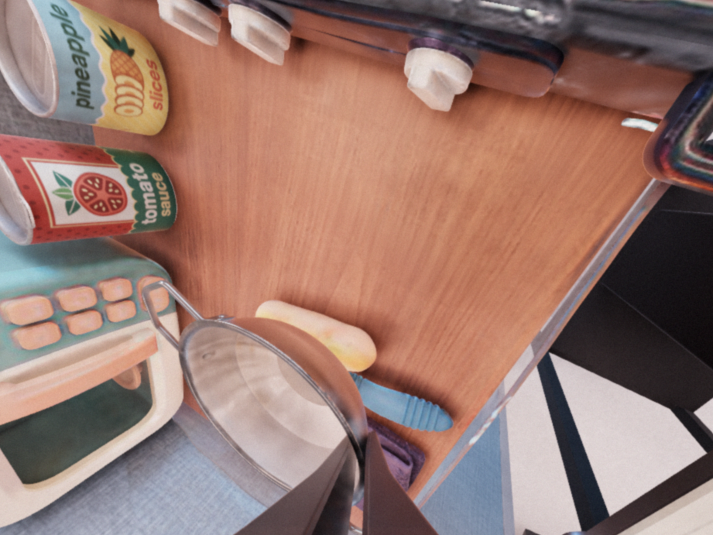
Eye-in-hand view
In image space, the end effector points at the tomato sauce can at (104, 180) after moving up.
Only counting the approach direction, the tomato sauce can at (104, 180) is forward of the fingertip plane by 4.8 in.
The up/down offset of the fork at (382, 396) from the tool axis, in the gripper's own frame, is 1.6 in down.
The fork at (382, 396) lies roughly 2.8 in from the fingertips.
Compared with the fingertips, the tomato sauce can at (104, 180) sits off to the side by 7.2 in to the left.
